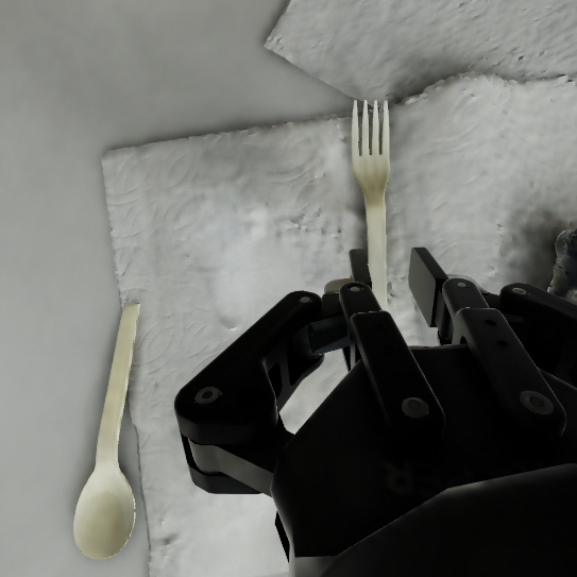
Seen from the camera, point x=132, y=408 lies at a depth of 22.9cm.
Of the pale yellow plastic spoon seen at x=102, y=493 and the plastic fork seen at x=372, y=173, the more distant from the viewpoint is the pale yellow plastic spoon.
Measured from the camera, point x=572, y=41 is 18.0cm away.
Point x=220, y=5 lies at roughly 21.0cm from the camera.
In this photo, of point x=200, y=251 and point x=489, y=445, the one closer to the camera is point x=489, y=445.
The camera's distance to point x=390, y=424 comes out to 6.9cm.
